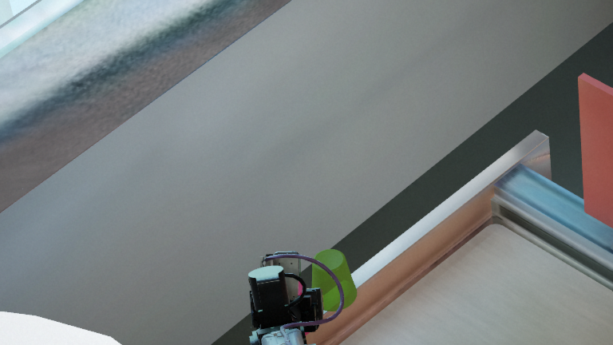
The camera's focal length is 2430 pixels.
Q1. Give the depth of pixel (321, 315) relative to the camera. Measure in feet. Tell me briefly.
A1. 13.0 ft from the camera.

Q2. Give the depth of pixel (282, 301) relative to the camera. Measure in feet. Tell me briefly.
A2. 12.5 ft from the camera.

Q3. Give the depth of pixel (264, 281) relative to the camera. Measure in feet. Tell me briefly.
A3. 12.5 ft from the camera.

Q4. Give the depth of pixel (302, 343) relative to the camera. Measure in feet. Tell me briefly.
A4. 12.2 ft from the camera.

